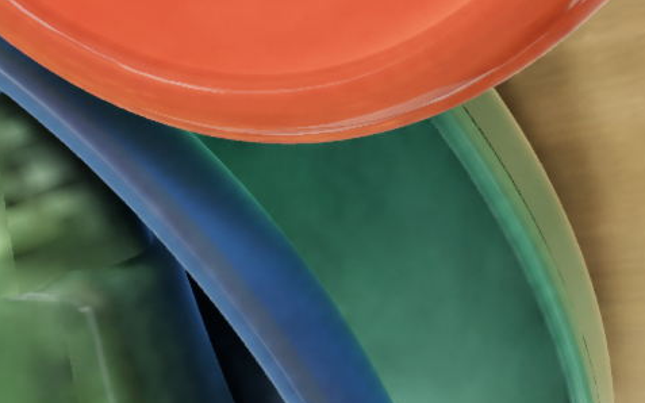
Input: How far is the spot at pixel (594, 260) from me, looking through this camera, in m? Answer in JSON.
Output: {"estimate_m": 0.14}
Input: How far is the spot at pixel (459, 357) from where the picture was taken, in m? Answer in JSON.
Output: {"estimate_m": 0.17}
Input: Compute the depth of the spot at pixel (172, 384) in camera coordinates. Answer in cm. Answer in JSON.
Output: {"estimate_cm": 12}
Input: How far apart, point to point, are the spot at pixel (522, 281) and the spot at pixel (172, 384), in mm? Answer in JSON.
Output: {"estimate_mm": 56}
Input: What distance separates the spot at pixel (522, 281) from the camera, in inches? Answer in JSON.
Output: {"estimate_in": 6}
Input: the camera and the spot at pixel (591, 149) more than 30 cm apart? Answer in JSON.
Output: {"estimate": false}
